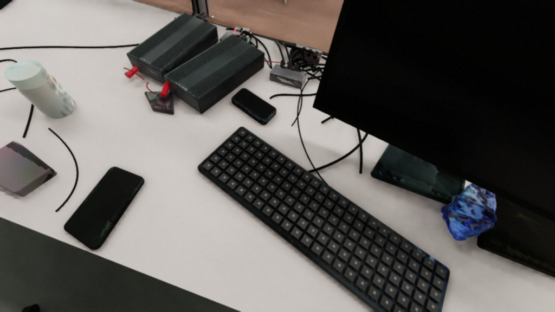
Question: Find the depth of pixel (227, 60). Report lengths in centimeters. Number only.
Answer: 61.3

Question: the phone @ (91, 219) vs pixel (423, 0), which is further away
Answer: phone @ (91, 219)

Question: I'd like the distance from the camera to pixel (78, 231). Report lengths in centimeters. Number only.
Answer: 40.7

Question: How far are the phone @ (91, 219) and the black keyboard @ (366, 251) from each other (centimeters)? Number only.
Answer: 48.2

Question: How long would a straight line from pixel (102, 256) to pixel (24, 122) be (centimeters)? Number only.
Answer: 37.3

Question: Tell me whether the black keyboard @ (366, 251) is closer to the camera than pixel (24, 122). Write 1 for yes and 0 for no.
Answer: 1

